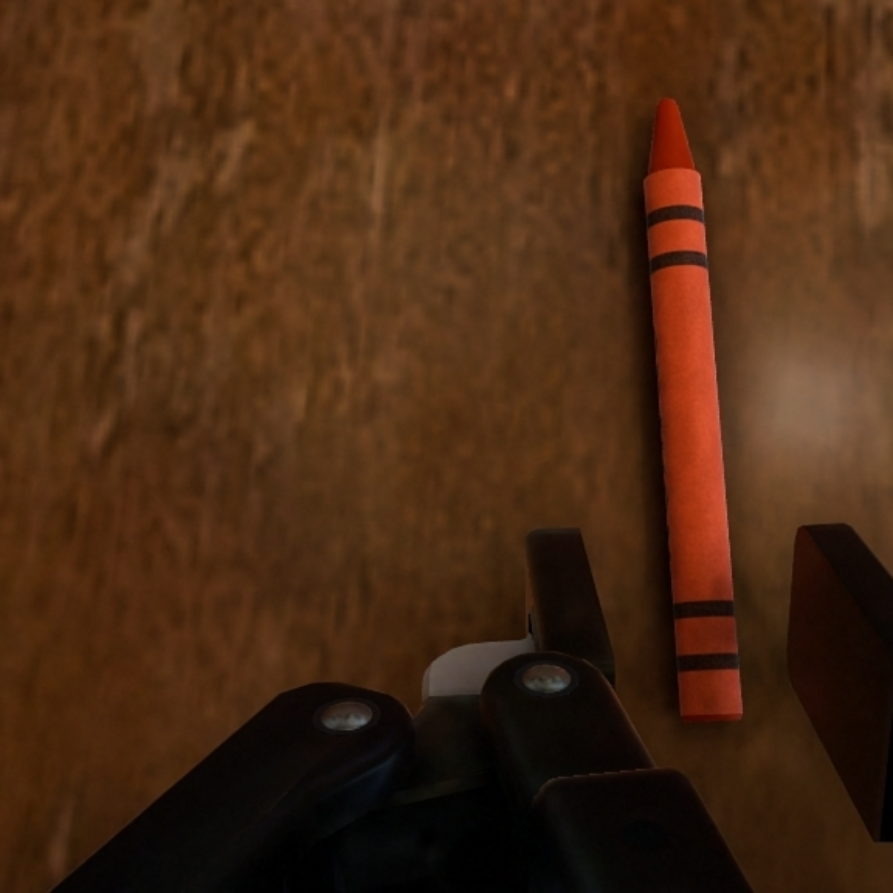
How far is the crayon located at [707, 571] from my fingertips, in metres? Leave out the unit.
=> 0.007
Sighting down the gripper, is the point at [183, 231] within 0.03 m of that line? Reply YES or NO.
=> NO
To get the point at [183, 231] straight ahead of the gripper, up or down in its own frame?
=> up
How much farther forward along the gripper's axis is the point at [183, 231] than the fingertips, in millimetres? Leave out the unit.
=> 39
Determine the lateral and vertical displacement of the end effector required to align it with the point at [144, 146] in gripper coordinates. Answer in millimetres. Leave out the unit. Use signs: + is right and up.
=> -73, 51
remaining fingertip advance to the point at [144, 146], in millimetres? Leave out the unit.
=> 45
